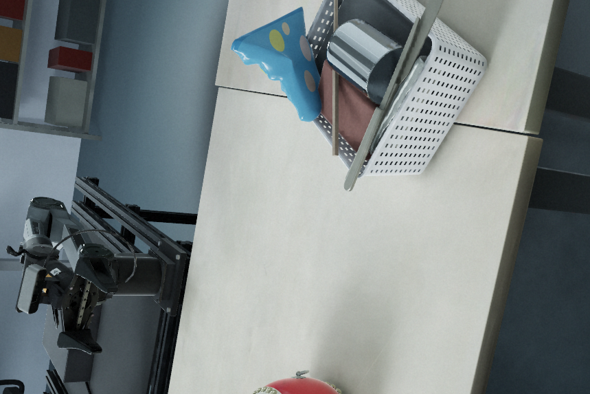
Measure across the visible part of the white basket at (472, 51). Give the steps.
Actual size ≈ 16.5 cm
Edge pixels: (395, 175), (463, 39)
Size in the image = √((463 - 395)² + (175 - 39)²) = 152 px
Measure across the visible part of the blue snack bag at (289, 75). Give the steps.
Actual size ≈ 12.6 cm
Edge pixels: (265, 24), (311, 120)
Size in the image = √((311 - 265)² + (120 - 24)²) = 106 px
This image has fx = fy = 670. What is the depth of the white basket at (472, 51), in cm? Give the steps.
Distance = focal length × actual size / size in the image = 670 × 16.5 / 152 = 72.7 cm
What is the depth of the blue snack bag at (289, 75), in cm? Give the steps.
Distance = focal length × actual size / size in the image = 670 × 12.6 / 106 = 79.6 cm
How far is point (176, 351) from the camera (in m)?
1.29
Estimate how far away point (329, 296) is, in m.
0.90
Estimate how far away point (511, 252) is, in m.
0.68
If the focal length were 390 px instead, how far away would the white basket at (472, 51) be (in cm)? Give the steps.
Distance = focal length × actual size / size in the image = 390 × 16.5 / 152 = 42.3 cm
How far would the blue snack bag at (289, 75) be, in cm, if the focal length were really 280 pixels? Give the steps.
Distance = focal length × actual size / size in the image = 280 × 12.6 / 106 = 33.3 cm
